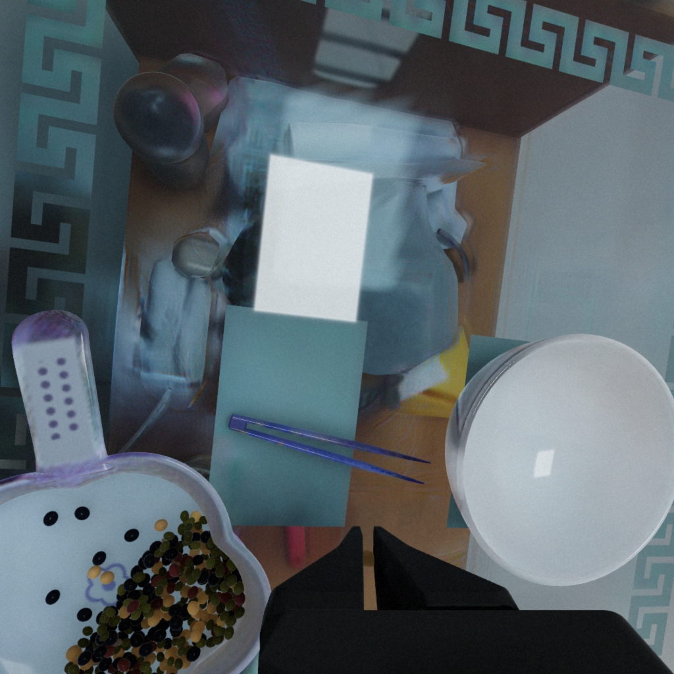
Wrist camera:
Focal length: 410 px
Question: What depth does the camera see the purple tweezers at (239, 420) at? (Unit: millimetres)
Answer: 211 mm

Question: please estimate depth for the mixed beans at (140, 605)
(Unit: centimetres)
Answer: 20.2 cm

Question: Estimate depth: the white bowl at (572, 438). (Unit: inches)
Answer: 9.5 in

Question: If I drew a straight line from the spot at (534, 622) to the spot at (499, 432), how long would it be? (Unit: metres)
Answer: 0.175 m

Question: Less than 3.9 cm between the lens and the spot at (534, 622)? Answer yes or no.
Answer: no

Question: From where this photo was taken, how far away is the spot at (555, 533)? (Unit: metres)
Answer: 0.222 m

